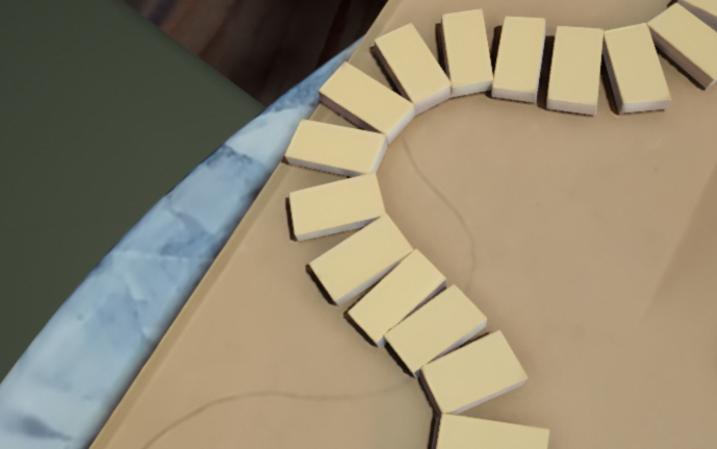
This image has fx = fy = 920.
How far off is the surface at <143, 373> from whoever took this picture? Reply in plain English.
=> 184mm, roughly.
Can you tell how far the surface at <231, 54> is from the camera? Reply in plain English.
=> The surface at <231, 54> sits about 1256mm away.
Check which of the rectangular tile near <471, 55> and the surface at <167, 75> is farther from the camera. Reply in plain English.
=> The more distant is the surface at <167, 75>.
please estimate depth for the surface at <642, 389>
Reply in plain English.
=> Roughly 169mm.
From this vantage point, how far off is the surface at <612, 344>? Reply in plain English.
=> 173mm or so.
